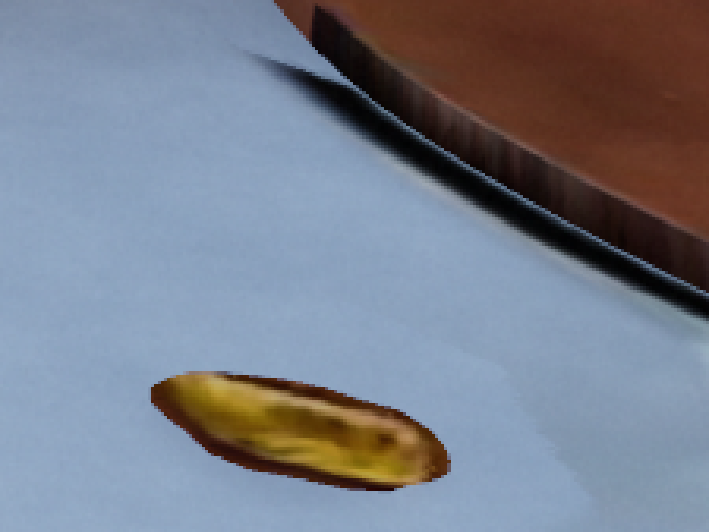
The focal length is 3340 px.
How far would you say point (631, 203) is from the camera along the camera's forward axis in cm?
46.3

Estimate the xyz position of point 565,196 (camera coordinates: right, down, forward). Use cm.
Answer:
(3.0, -1.0, 47.1)

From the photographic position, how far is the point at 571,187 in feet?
1.540

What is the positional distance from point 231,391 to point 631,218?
0.257 feet

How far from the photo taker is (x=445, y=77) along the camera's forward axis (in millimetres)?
497

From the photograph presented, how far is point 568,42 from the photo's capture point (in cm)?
51.7

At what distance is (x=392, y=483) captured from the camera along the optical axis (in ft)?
1.290

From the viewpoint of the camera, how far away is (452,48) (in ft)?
1.666

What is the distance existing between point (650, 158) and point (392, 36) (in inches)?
2.03

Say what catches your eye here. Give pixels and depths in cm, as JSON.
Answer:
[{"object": "fallen leaf", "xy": [269, 442], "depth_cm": 39.9}]

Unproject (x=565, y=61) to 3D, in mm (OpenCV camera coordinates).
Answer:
(32, -31, 509)

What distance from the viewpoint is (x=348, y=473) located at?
394 mm

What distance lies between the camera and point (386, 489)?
391 millimetres
